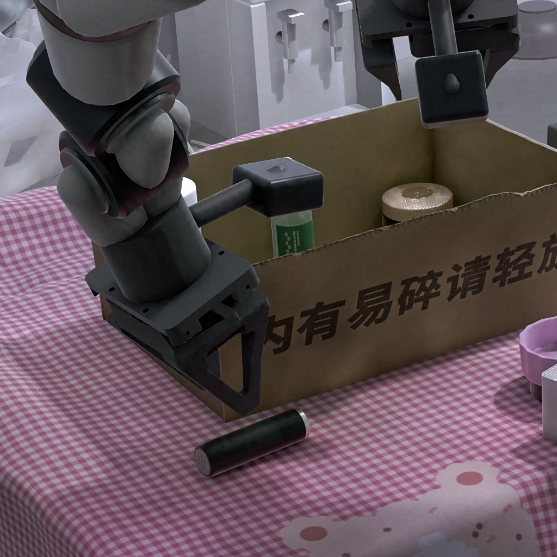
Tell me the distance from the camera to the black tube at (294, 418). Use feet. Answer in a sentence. It's 4.1 ft away.
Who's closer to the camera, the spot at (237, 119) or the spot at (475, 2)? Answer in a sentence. The spot at (475, 2) is in front.
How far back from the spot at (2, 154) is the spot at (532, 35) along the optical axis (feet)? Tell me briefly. 1.8 ft, approximately.
